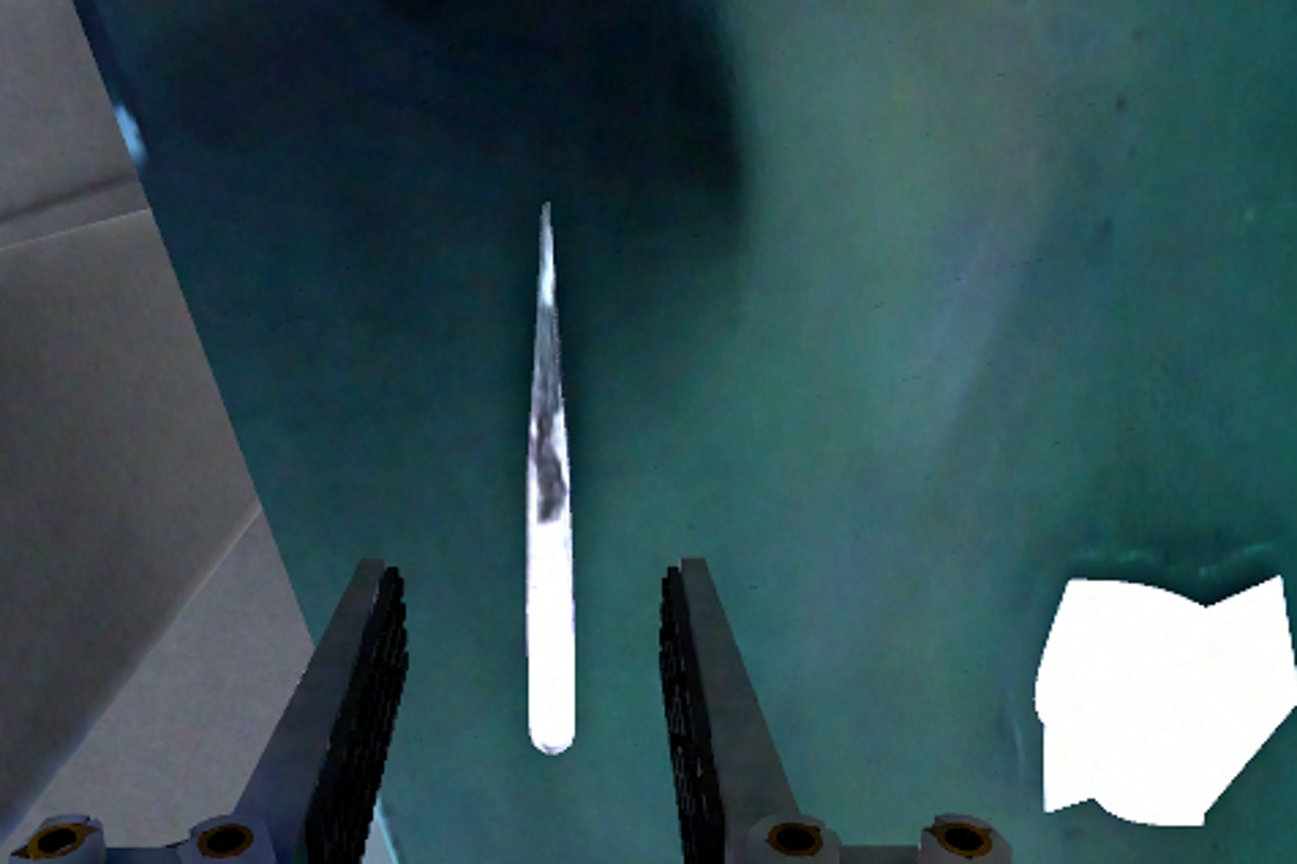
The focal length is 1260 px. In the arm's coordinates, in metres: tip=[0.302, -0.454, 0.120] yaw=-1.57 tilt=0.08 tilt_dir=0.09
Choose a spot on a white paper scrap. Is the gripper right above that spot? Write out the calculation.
White paper scrap: at (1148, 693)
Where the gripper would land: (543, 506)
Error right in the picture ≈ 0.143 m
Error up in the picture ≈ -0.048 m
Picture right, in the arm's axes = (cos(yaw), sin(yaw)) = (cos(-1.57), sin(-1.57)) = (0.001, -1.000)
Picture up, in the arm's axes = (-sin(yaw), cos(yaw)) = (1.000, 0.001)
Move = error right × picture right + error up × picture up = 0.143 × (0.001, -1.000) + (-0.048) × (1.000, 0.001) = (-0.048, -0.143) m
Target = tip + move = (0.302, -0.454) + (-0.048, -0.143) = (0.254, -0.597) m
Length of the move = √((-0.048)² + (-0.143)²) = 0.151 m
Lined up (within 0.02 m)? 0.151 ≥ 0.02, so no
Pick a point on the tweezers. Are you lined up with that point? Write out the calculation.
Tweezers: at (549, 483)
Where the gripper would land: (543, 506)
Error right in the picture ≈ 0.002 m
Error up in the picture ≈ 0.006 m
Picture right, in the arm's axes = (cos(yaw), sin(yaw)) = (cos(-1.57), sin(-1.57)) = (0.001, -1.000)
Picture up, in the arm's axes = (-sin(yaw), cos(yaw)) = (1.000, 0.001)
Move = error right × picture right + error up × picture up = 0.002 × (0.001, -1.000) + 0.006 × (1.000, 0.001) = (0.006, -0.002) m
Target = tip + move = (0.302, -0.454) + (0.006, -0.002) = (0.308, -0.456) m
Length of the move = √(0.006² + (-0.002)²) = 0.006 m
Lined up (within 0.02 m)? 0.006 < 0.02, so yes
